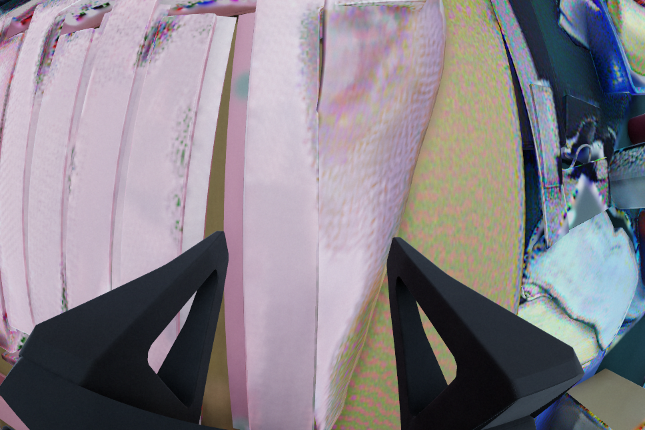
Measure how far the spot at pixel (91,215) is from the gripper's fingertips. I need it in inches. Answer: 5.3 inches
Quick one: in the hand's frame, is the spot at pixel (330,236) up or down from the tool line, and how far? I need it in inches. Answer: Down 1.0 inches
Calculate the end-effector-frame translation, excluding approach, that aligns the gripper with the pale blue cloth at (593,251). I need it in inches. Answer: Right 13.1 inches, then down 4.5 inches
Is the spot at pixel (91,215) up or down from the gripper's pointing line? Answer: Down
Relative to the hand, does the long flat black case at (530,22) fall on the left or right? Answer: Right
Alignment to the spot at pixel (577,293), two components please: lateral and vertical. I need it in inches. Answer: Right 12.1 inches, then down 6.1 inches
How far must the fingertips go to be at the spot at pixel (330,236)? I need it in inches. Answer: 1.8 inches
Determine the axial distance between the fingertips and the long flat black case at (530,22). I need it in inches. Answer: 9.5 inches
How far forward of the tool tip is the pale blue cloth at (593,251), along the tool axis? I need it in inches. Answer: 3.7 inches
